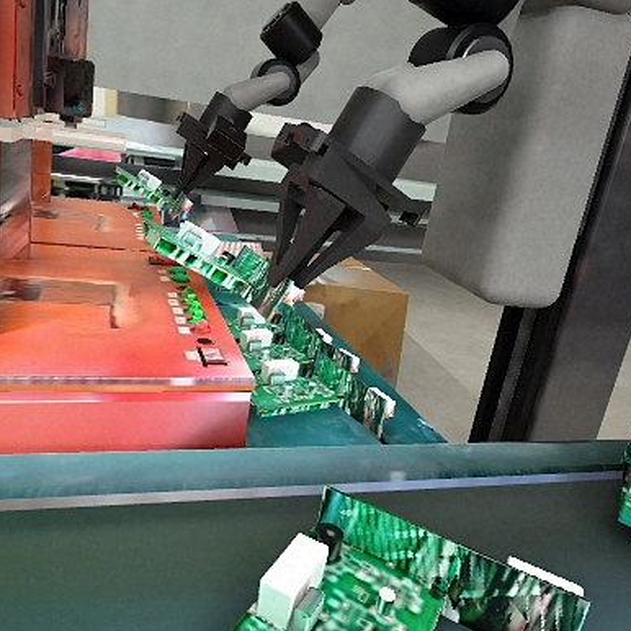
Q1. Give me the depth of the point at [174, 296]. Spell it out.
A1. Forty-six centimetres

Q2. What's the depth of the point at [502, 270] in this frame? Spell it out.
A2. Fifty-seven centimetres

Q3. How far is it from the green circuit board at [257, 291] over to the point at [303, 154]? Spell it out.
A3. Twelve centimetres

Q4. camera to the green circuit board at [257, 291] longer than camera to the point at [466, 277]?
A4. No

